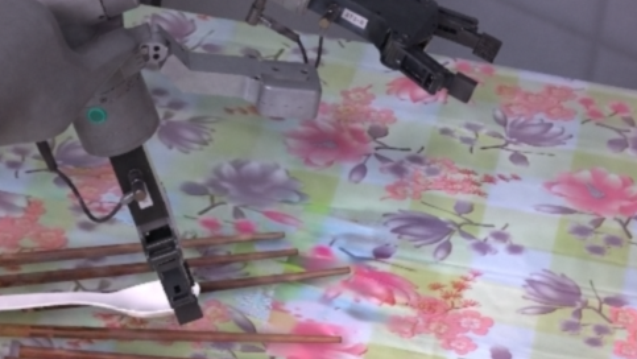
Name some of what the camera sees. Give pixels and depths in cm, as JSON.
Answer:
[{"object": "brown chopstick", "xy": [52, 329], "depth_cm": 221.3}, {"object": "white spoon", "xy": [131, 301], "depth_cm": 226.0}]

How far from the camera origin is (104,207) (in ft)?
7.822

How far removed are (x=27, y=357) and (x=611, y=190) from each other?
0.560 meters

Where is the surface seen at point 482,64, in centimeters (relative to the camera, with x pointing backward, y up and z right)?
(-267.3, 10.1, 14.3)

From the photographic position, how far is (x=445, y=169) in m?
2.501

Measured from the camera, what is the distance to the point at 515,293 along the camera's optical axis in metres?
2.344

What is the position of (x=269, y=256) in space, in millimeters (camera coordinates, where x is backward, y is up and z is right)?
(-2344, -59, -37)

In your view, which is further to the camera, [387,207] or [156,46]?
[387,207]

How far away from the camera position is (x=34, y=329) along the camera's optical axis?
2.210 meters

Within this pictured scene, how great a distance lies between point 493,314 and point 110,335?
29.9 cm

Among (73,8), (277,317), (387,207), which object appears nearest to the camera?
(73,8)

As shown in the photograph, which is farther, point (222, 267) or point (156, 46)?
point (222, 267)

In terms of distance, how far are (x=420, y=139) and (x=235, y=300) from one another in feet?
1.035

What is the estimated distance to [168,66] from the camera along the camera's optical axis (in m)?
2.066

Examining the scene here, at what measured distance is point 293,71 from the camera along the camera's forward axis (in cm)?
209.3

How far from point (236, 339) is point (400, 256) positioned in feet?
0.628

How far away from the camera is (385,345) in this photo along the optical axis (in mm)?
2261

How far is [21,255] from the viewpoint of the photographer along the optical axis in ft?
7.528
